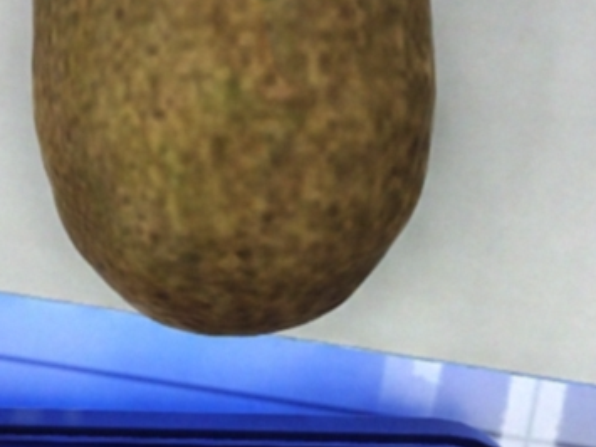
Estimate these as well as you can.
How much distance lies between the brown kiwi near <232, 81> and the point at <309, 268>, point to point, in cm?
Best guess: 2.4 cm.
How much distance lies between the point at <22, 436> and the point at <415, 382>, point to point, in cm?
Best guess: 31.9 cm.
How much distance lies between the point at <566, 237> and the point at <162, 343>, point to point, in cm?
Best guess: 76.5 cm.
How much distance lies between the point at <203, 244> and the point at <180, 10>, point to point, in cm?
Best guess: 2.6 cm.
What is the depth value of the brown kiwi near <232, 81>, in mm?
I'd estimate 133 mm.
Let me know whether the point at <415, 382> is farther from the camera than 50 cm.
Yes.
